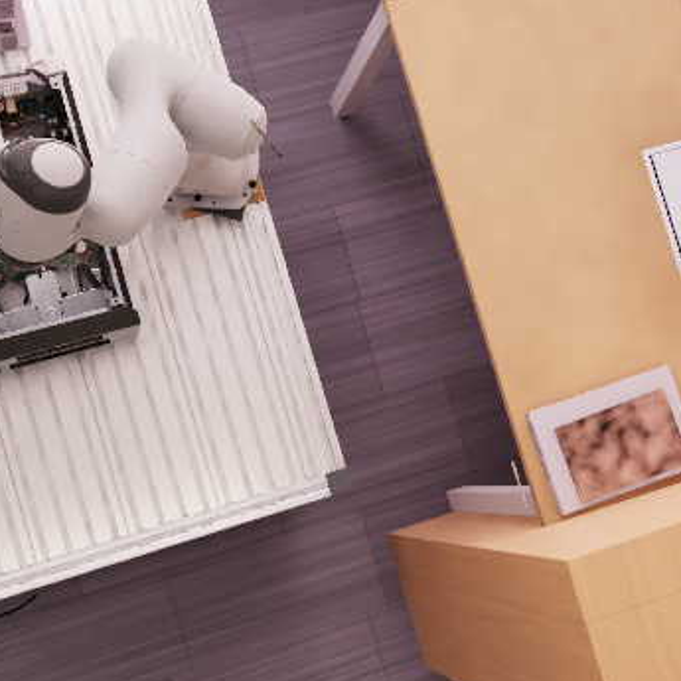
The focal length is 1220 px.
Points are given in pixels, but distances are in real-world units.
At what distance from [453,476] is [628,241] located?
904mm

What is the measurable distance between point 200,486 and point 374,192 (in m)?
1.210

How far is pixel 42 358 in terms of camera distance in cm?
208.0

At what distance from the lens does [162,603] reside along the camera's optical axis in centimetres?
290.0

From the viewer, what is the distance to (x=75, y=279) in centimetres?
211.3

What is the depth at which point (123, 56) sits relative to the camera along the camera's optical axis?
5.848ft

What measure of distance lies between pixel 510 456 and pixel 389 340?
429mm

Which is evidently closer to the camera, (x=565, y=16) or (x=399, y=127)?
(x=565, y=16)

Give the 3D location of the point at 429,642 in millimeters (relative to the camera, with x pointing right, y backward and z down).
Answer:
(211, -2905, 719)

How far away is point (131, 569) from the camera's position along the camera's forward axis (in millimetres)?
2893

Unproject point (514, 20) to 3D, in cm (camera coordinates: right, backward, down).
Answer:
(34.4, -242.3, -63.4)

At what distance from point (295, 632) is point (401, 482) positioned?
450mm

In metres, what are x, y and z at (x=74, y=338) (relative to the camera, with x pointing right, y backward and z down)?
(-0.424, -1.942, -0.003)

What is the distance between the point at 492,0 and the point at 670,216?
55.4 cm

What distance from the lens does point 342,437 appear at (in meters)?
3.029

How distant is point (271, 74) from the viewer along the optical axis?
3.084m

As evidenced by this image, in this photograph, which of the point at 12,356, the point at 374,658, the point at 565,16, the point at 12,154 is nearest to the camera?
the point at 12,154

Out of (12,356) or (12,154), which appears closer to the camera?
(12,154)

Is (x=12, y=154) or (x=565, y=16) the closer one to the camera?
(x=12, y=154)

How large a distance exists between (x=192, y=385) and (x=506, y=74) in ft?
2.892

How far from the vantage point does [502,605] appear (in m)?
2.260

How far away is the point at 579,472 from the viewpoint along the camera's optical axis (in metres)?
2.305

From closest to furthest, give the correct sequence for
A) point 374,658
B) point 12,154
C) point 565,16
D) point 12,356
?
point 12,154, point 12,356, point 565,16, point 374,658
